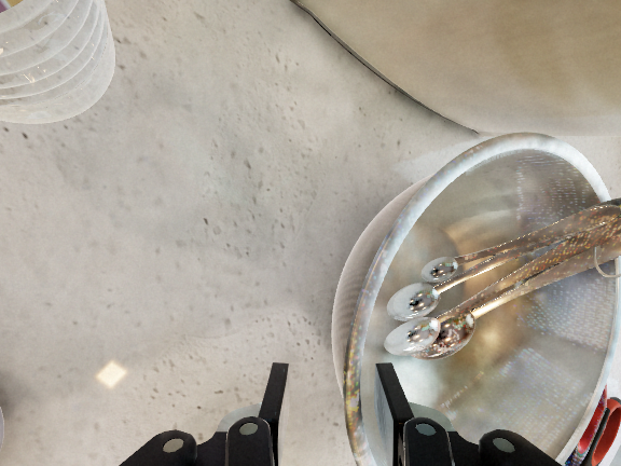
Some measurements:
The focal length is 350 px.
(1) the metal measuring spoons at [584, 248] vs point [202, 42], which is further away
Solution: the metal measuring spoons at [584, 248]
(2) Could you estimate how far point [526, 26] is from the camera? Answer in cm.
Solution: 11.4 cm
(3) Check the photo: how much farther is point [456, 391] than point [525, 55]? Answer in cm.
Solution: 10.7 cm
(4) how far away is point [215, 225] from the camera in this shot
Answer in cm.
Solution: 17.4 cm
(5) please estimate depth for point [534, 8]
Answer in cm.
Solution: 10.6 cm
